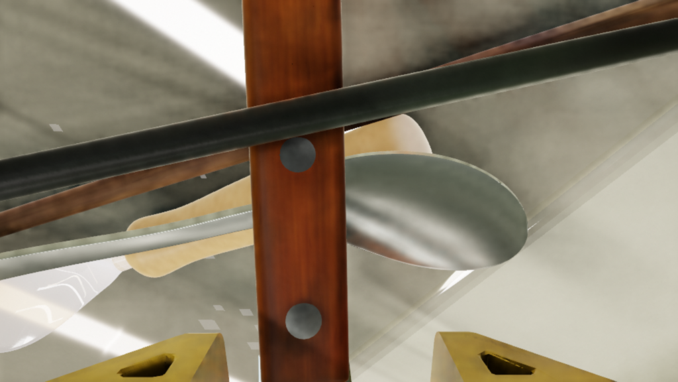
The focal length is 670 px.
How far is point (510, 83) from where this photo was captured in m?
0.109

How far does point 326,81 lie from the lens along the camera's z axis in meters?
0.105

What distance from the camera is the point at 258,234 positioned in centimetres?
10.3

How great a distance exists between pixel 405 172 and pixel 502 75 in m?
0.035

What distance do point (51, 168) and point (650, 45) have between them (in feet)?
0.331

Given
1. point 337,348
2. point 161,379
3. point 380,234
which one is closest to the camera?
point 161,379

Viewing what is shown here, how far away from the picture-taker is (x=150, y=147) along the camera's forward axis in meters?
0.088

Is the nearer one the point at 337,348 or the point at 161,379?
the point at 161,379

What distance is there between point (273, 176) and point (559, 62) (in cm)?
5.2

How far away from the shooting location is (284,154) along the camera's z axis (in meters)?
0.103

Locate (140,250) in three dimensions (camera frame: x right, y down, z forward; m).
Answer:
(-0.046, 0.014, 0.155)

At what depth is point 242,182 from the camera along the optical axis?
6.22 inches

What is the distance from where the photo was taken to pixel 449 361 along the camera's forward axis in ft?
0.269

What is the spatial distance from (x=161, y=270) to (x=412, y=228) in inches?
2.48

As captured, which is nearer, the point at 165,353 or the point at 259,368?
the point at 165,353

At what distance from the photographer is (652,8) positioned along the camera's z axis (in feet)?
0.446

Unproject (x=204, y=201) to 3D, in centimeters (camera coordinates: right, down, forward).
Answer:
(-3.2, 0.3, 16.0)

